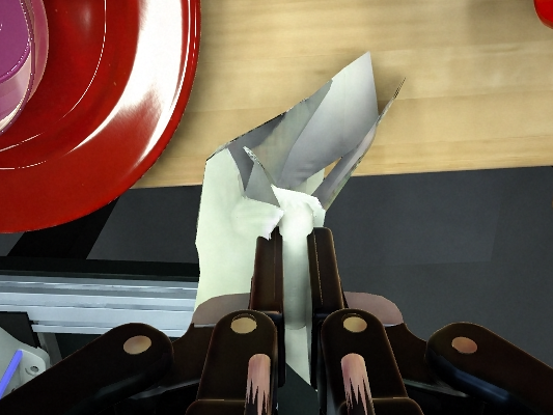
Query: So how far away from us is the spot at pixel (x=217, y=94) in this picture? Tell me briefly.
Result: 279 mm or so.
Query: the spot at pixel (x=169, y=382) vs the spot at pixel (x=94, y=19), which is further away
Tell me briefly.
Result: Farther: the spot at pixel (x=94, y=19)
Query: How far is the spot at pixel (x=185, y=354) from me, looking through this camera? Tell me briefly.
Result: Roughly 97 mm from the viewpoint.
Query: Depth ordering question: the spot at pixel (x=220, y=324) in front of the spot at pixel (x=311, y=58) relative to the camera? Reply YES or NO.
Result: YES
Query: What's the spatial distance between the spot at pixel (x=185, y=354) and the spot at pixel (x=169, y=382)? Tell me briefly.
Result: About 7 mm.
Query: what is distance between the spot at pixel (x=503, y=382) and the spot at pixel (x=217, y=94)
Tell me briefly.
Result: approx 225 mm
